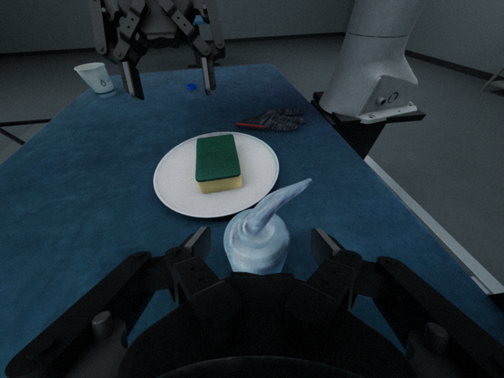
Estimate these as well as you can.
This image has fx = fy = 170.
hand-frame displacement to pixel (371,47) = Right by 20 centimeters, up by 27 centimeters, forward by 21 centimeters.
pixel (218,120) horizontal offset from tool tip = Left by 10 centimeters.
move to pixel (476,302) in tool frame = Right by 21 centimeters, down by 7 centimeters, forward by 1 centimeter.
gripper advance to level with pixel (218,120) = 29 centimeters.
